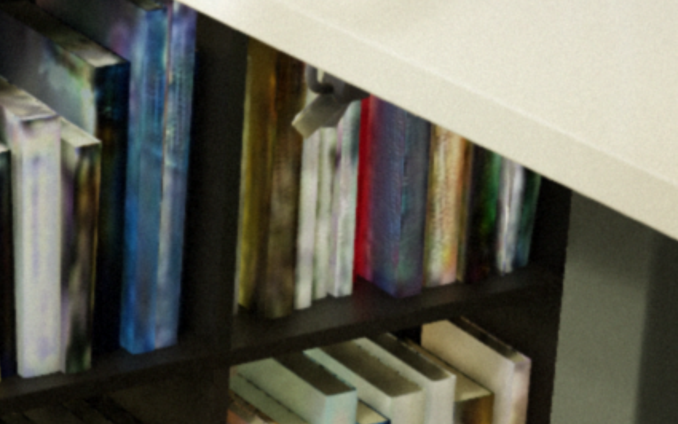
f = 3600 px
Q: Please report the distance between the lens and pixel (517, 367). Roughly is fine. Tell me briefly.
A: It's about 3.1 metres away.
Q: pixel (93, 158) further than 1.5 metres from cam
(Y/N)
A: Y
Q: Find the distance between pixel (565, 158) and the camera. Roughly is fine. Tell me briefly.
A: Roughly 1.8 metres.
